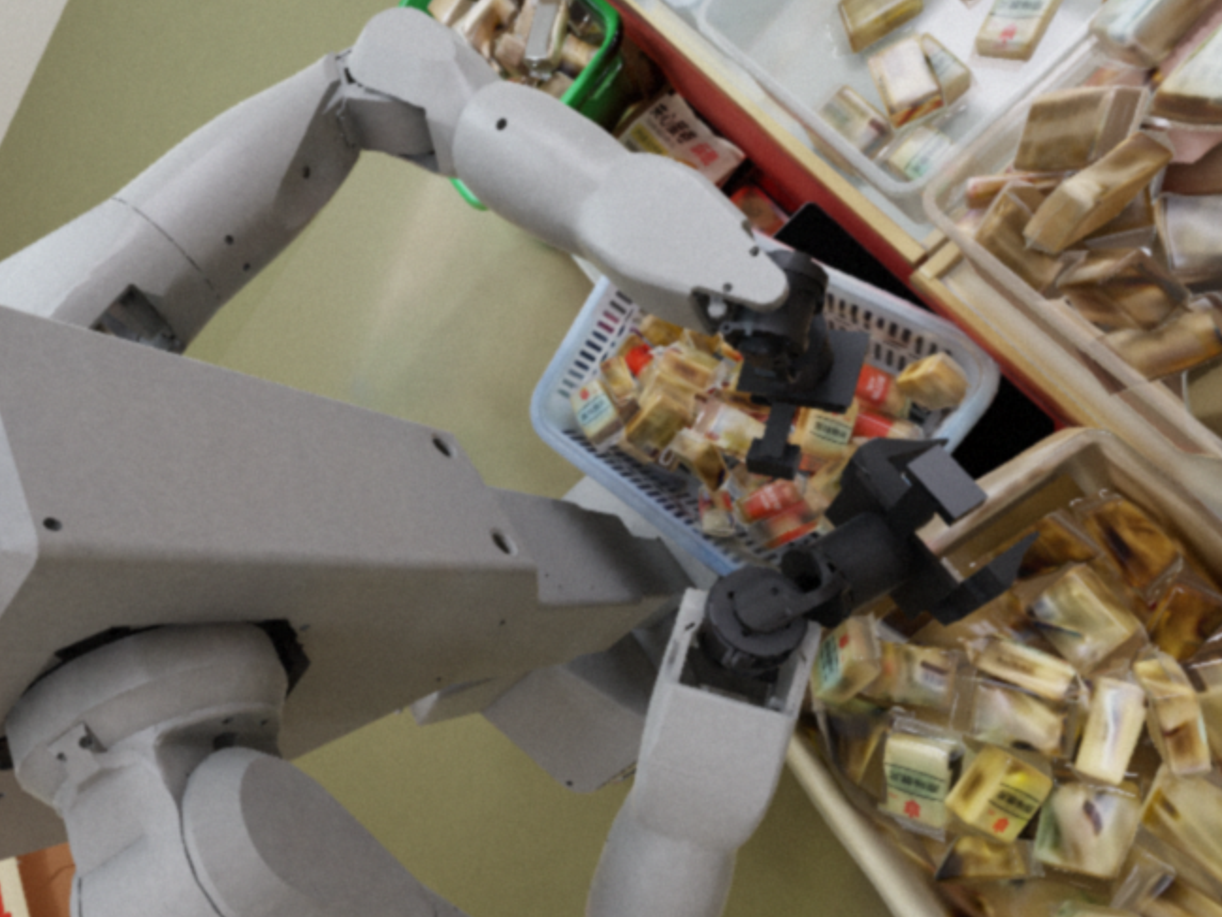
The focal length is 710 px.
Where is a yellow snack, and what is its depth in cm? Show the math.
Pixel: (1004, 782)
Edges: (965, 839), (1028, 751)
Span in the image = √((1028 - 965)² + (839 - 751)²) = 108 px
Real span ≈ 8.9 cm
Depth = focal length × real span / span in the image = 710 × 8.9 / 108 = 58.5 cm
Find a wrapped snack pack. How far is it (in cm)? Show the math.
Pixel: (1098, 294)
Edges: (1125, 248), (1125, 327)
Span in the image = 327 - 248 = 79 px
Real span ≈ 5.3 cm
Depth = focal length × real span / span in the image = 710 × 5.3 / 79 = 47.6 cm
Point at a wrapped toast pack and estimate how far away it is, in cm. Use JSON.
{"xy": [1085, 209], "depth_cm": 45.3}
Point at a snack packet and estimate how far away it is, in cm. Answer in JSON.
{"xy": [546, 6], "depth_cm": 94.2}
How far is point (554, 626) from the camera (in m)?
0.834
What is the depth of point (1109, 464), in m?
0.535
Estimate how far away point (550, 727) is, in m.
1.175
